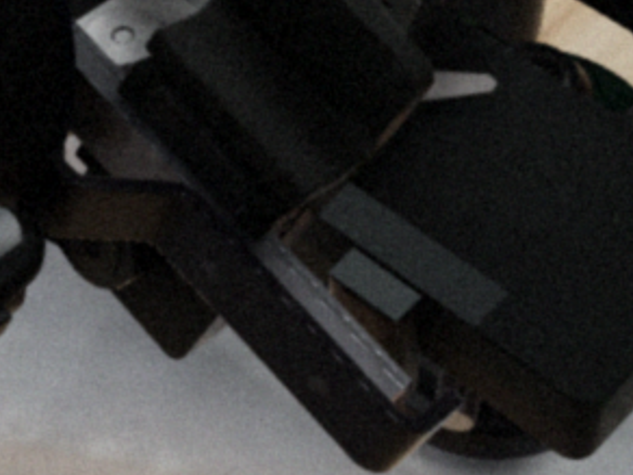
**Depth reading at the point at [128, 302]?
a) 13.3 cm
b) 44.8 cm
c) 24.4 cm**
c)

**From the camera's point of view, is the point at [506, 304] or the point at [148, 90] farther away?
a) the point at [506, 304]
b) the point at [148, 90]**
a)

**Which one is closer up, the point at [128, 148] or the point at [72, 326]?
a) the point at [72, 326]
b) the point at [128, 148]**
b)

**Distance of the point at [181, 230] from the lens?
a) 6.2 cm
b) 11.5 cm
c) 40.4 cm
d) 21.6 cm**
d)

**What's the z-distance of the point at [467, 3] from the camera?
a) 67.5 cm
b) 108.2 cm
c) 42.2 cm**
c)

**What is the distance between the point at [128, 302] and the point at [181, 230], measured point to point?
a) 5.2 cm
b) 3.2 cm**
b)

